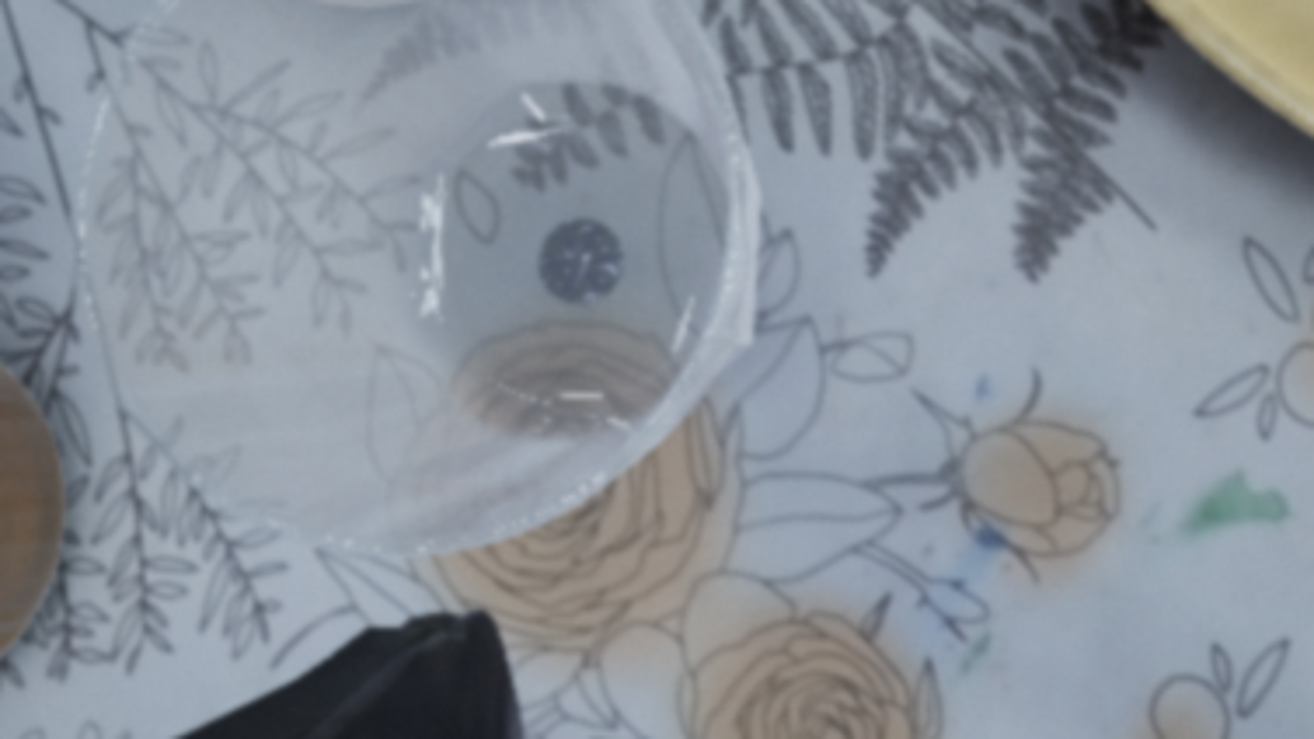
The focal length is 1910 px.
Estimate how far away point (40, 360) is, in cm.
23.8
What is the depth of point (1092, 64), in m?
0.24
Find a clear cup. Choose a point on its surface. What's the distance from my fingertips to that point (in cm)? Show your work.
Where the fingertips would meet: at (1064, 567), depth ≈ 9.6 cm
Clear cup: at (440, 270), depth ≈ 23.0 cm
Forward = object depth − fingertip depth = 23.0 − 9.6 = 13.4 cm
Right of the fingertips ≈ -6.5 cm
Down from the fingertips ≈ -0.4 cm
Total distance = √(forward² + right² + down²) = √(13.4² + (-6.5)² + (-0.4)²) = 14.9 cm
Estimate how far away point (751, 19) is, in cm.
24.0
